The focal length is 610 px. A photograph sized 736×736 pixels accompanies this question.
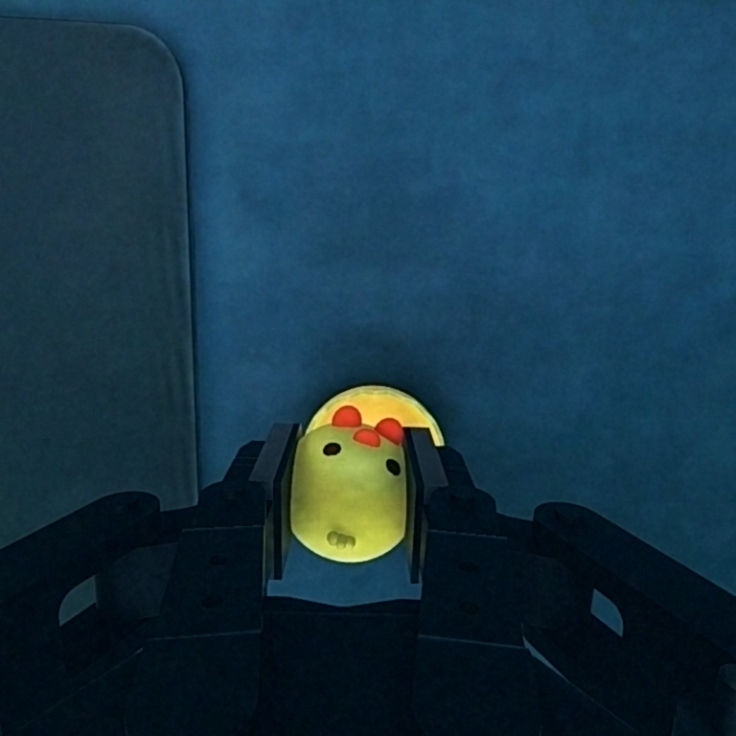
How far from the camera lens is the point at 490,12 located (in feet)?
0.590

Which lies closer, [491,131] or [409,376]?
[491,131]

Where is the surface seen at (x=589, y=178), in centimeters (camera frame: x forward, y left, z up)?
(19.3, -7.0, 5.9)

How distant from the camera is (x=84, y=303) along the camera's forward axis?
0.652ft

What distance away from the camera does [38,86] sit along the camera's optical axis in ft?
0.594

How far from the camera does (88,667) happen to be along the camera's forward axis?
9.7 centimetres

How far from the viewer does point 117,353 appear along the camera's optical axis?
0.667ft

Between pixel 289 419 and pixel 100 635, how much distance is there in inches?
4.50

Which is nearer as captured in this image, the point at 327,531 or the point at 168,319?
the point at 327,531

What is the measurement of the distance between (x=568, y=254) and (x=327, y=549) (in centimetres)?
12.4

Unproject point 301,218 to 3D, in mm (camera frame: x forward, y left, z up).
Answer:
(195, 21, 47)

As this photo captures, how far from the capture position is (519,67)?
18.4 centimetres

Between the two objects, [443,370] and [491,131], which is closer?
[491,131]

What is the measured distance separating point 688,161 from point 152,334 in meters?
0.179

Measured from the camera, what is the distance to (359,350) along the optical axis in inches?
8.15

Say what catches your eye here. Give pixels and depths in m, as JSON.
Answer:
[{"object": "yellow toy bird", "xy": [360, 463], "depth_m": 0.138}]

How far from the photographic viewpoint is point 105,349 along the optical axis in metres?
0.203

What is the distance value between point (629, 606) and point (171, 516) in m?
0.079
